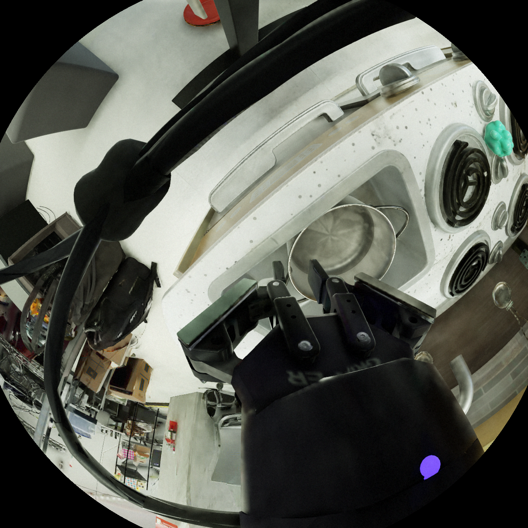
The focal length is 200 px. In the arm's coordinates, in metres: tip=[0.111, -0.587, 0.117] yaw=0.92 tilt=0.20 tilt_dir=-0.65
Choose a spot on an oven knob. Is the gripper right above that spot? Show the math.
Oven knob: pixel (387, 75)
Where the gripper would land: (290, 252)
Error right in the picture ≈ 0.119 m
Error up in the picture ≈ 0.201 m
Picture right, in the arm's axes = (cos(yaw), sin(yaw)) = (cos(0.92), sin(0.92)) = (0.606, 0.796)
Picture up, in the arm's axes = (-sin(yaw), cos(yaw)) = (-0.796, 0.606)
Move = error right · picture right + error up · picture up = 0.119 · (0.606, 0.796) + 0.201 · (-0.796, 0.606) = (-0.088, 0.217) m
Target = tip + move = (0.111, -0.587) + (-0.088, 0.217) = (0.023, -0.370) m
Length of the move = √((-0.088)² + 0.217²) = 0.234 m
Lined up (within 0.02 m)? 0.234 ≥ 0.02, so no
